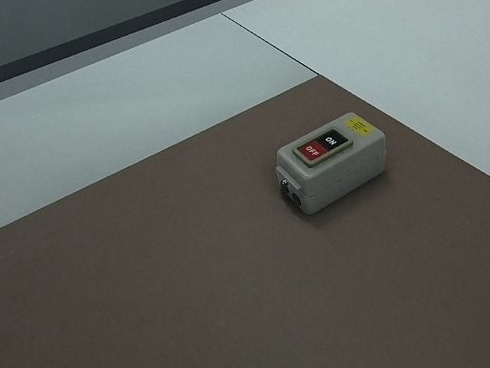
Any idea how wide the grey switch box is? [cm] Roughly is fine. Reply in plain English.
Maybe 7 centimeters.
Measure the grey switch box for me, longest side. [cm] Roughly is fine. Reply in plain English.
Maybe 11 centimeters.
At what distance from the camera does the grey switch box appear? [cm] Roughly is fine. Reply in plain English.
Approximately 32 centimeters.
